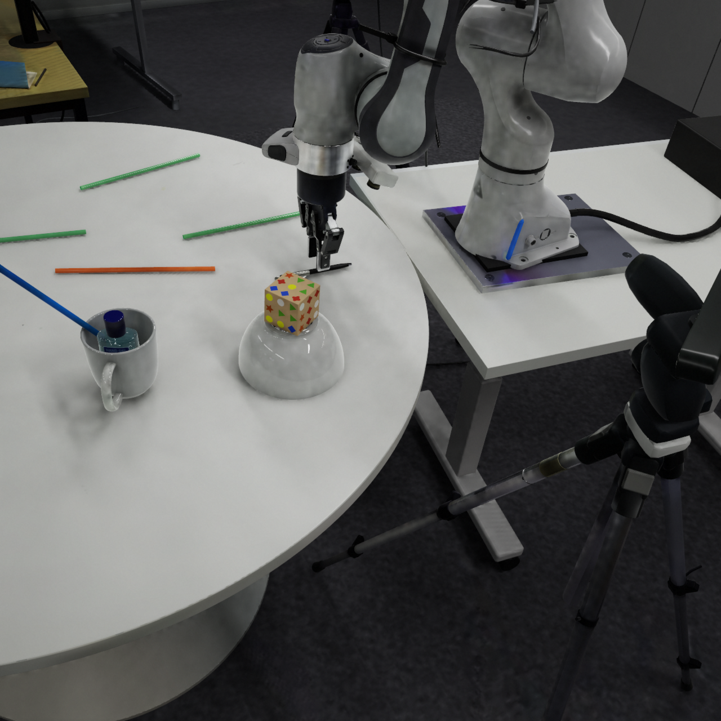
1. does the patterned cube at column 283, row 312 exceed 1400 mm in distance from the camera
no
2. Relative to the camera, is the orange stick at column 174, row 269 farther off than the blue rod at column 3, row 270?
yes
3. Please tell me the depth of pixel column 302, row 423 as seen from the camera. Report lengths in millimeters.
about 976 mm
4. how much farther is pixel column 542, row 424 compared to pixel column 199, row 167
Report lengths in millimeters.
about 571 mm
5. What's the depth of pixel column 235, row 681 in this frame, in millimeters?
about 1448 mm
6. Pixel column 276, row 387 is further than pixel column 94, row 575 by how much, in millimeters?
about 204 mm
7. Would you say the white bowl at column 315, row 354 lies more than 500 mm from where the camera is?
yes
8. How far into the scene is pixel column 190, row 178, counting from the camera, in millimeters?
about 1424 mm
